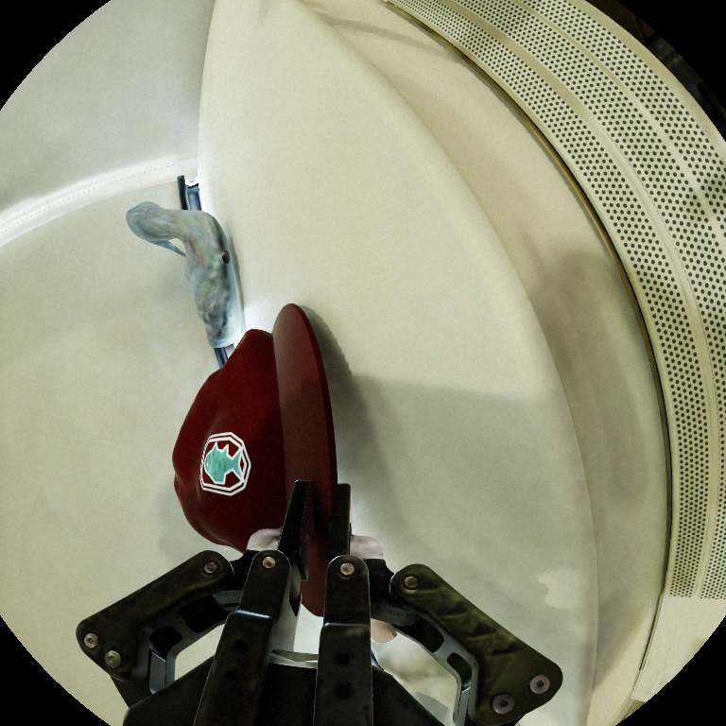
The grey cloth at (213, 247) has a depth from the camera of 26.5 centimeters.
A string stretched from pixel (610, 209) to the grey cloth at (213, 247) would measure 34.1 centimeters.
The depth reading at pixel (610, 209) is 13.8 centimeters.
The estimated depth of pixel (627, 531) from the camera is 10.3 centimeters.
